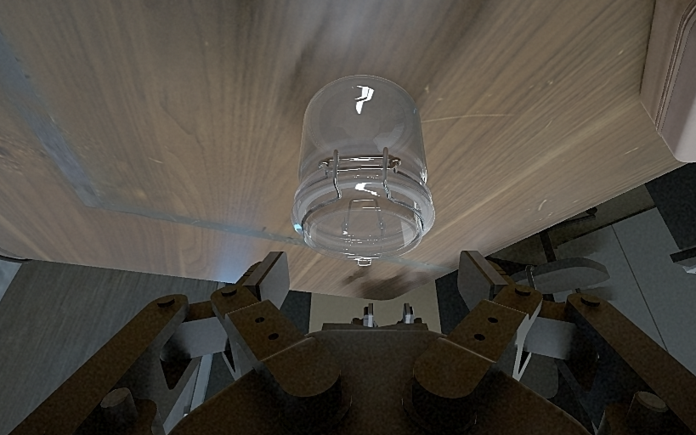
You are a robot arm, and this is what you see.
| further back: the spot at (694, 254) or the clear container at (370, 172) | the spot at (694, 254) |
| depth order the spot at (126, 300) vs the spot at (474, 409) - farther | the spot at (126, 300) |
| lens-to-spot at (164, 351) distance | 9.7 centimetres |
